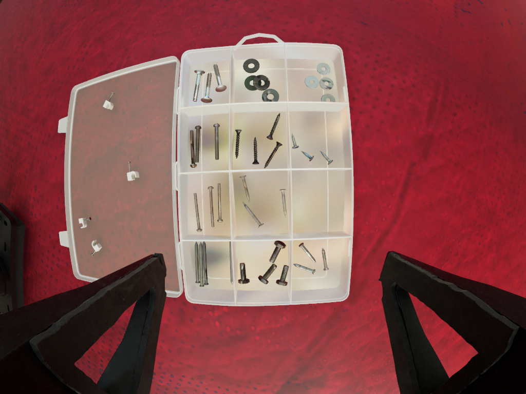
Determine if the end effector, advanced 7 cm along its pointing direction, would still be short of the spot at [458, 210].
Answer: Yes
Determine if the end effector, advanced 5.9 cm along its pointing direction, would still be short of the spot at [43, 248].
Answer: Yes
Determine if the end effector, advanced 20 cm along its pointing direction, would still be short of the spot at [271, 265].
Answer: No
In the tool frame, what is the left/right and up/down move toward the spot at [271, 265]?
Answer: 0.4 cm right and 9.2 cm down
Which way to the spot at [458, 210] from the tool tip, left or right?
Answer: Right
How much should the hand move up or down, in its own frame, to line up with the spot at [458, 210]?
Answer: 4.7 cm down
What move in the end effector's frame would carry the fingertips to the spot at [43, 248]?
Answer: 31.0 cm left, 10.6 cm down and 11.6 cm forward
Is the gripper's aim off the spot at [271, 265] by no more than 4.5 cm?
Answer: No
